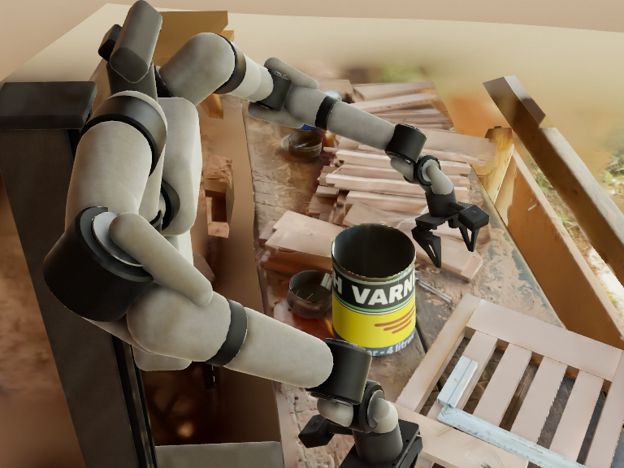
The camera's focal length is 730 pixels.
[INFO] estimated width of the open metal tin at (309, 149): 0.3 ft.
[INFO] closer to camera (the try square at (517, 446) vs the wooden board at (310, 255)): The try square.
